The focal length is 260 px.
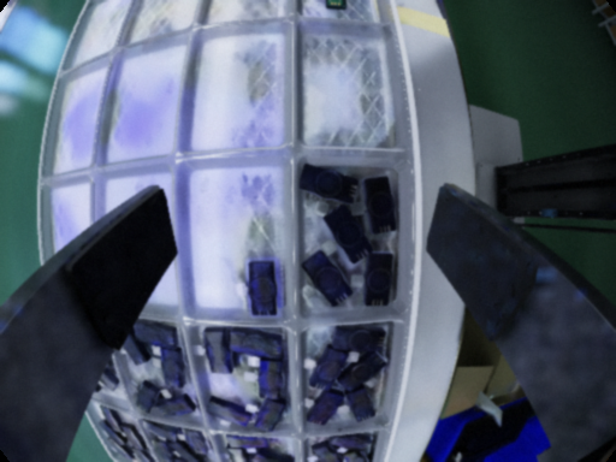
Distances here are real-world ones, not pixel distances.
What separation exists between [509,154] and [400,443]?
84.7cm

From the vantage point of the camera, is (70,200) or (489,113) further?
(489,113)

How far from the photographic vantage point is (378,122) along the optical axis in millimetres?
151

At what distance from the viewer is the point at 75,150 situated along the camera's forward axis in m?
0.141

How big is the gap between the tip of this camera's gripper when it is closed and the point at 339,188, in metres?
0.073

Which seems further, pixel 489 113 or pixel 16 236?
pixel 489 113

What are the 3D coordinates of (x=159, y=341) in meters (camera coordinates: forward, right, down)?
(0.146, -0.101, 0.075)

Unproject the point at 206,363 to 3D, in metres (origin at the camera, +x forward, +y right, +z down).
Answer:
(0.156, -0.071, 0.093)

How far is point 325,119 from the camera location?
0.492 ft

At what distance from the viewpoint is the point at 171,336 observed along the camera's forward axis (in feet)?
0.480

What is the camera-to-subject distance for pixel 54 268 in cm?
3.1

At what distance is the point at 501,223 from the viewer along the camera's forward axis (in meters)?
0.049

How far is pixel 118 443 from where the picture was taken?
151mm

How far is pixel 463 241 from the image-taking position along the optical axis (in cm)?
6.2

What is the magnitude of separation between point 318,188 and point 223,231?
0.062 metres

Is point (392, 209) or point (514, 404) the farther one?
point (514, 404)

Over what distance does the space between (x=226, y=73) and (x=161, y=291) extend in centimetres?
15.1

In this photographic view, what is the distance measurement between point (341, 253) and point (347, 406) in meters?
0.119

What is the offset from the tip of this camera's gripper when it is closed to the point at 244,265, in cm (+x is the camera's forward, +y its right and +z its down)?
(7.5, -3.7, 2.4)

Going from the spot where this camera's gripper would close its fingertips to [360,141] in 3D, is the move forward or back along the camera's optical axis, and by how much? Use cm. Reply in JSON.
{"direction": "forward", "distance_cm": 7.3}

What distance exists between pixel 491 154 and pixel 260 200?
2.584ft

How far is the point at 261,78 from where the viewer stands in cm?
14.6

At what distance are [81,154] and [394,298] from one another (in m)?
0.255

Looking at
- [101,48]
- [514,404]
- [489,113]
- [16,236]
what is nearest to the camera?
[101,48]

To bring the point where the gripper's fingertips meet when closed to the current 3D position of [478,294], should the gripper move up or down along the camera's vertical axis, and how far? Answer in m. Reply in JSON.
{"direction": "down", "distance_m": 0.019}

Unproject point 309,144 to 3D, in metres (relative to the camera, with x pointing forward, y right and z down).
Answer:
(0.151, 0.001, -0.052)

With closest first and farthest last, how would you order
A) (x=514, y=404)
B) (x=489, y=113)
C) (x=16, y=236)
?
(x=16, y=236), (x=489, y=113), (x=514, y=404)
